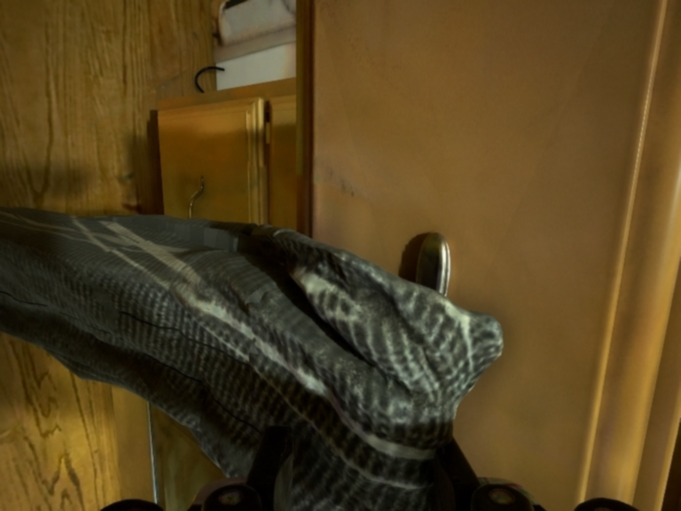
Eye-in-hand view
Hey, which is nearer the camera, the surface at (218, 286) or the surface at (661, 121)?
The surface at (661, 121).
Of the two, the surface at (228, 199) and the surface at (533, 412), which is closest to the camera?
The surface at (533, 412).
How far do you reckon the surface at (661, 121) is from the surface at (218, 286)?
137 millimetres.
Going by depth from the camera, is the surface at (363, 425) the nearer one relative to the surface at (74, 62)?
Yes.
